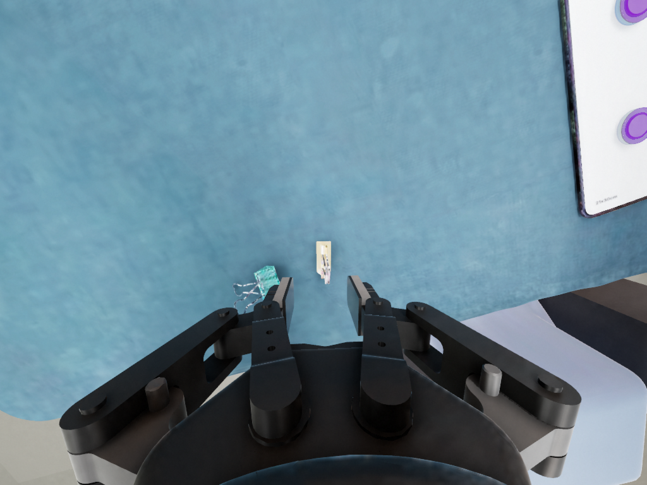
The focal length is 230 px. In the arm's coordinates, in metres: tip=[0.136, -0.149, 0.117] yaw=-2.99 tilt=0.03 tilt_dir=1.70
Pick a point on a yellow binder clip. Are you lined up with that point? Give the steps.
Yellow binder clip: pixel (323, 259)
Where the gripper would land: (318, 257)
Gap right in the picture ~ 0.005 m
Gap up in the picture ~ 0.004 m
Picture right, in the arm's axes = (cos(yaw), sin(yaw)) = (cos(-2.99), sin(-2.99)) = (-0.989, -0.151)
Picture up, in the arm's axes = (-sin(yaw), cos(yaw)) = (0.151, -0.989)
Move = gap right * picture right + gap up * picture up = 0.005 * (-0.989, -0.151) + 0.004 * (0.151, -0.989) = (-0.004, -0.005) m
Target = tip + move = (0.136, -0.149) + (-0.004, -0.005) = (0.132, -0.154) m
Distance to move = sqrt((-0.004)**2 + (-0.005)**2) = 0.006 m
Lined up (within 0.02 m)? 0.006 < 0.02, so yes
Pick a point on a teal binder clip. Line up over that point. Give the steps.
Teal binder clip: pixel (265, 280)
Where the gripper would land: (318, 257)
Gap right in the picture ~ -0.052 m
Gap up in the picture ~ -0.019 m
Picture right, in the arm's axes = (cos(yaw), sin(yaw)) = (cos(-2.99), sin(-2.99)) = (-0.989, -0.151)
Picture up, in the arm's axes = (-sin(yaw), cos(yaw)) = (0.151, -0.989)
Move = gap right * picture right + gap up * picture up = -0.052 * (-0.989, -0.151) + (-0.019) * (0.151, -0.989) = (0.049, 0.027) m
Target = tip + move = (0.136, -0.149) + (0.049, 0.027) = (0.185, -0.122) m
Distance to move = sqrt(0.049**2 + 0.027**2) = 0.056 m
Lined up before the move (within 0.02 m)? 0.056 >= 0.02, so no
